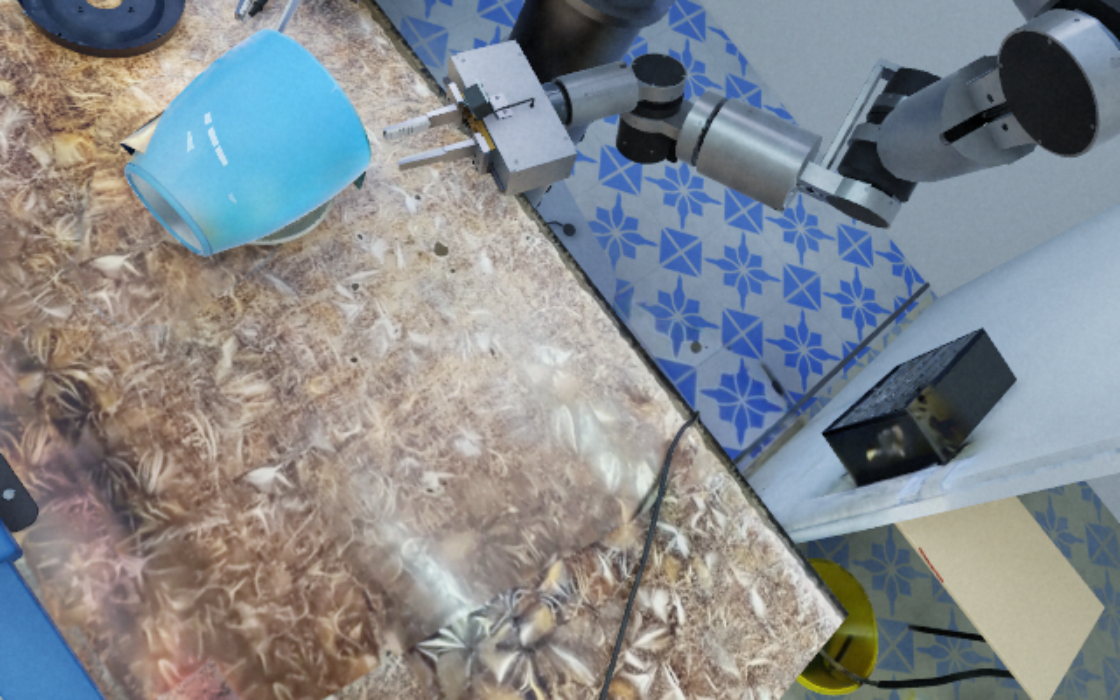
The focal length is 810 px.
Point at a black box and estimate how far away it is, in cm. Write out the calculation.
Location: (917, 431)
Edge pixels: (843, 466), (1004, 358)
Apparent size = √((1004 - 843)² + (466 - 358)²) = 194 px
True size ≈ 31.8 cm
Distance from the camera = focal length · true size / apparent size = 810 · 31.8 / 194 = 132.8 cm
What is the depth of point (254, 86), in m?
0.69
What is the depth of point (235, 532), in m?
0.71
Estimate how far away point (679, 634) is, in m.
0.82
